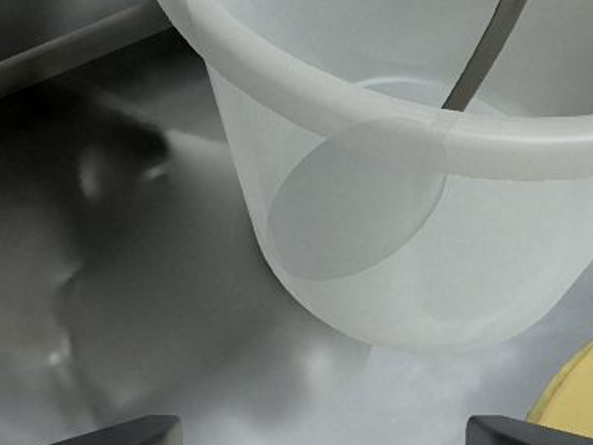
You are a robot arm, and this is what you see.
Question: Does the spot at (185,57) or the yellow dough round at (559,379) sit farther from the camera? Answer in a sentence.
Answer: That would be the spot at (185,57).

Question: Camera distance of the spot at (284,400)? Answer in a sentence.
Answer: Its depth is about 0.220 metres.

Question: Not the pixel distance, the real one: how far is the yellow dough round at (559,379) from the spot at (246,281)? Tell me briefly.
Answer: About 0.079 metres apart.

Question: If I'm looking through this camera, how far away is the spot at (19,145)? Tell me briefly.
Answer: Maybe 0.255 metres.

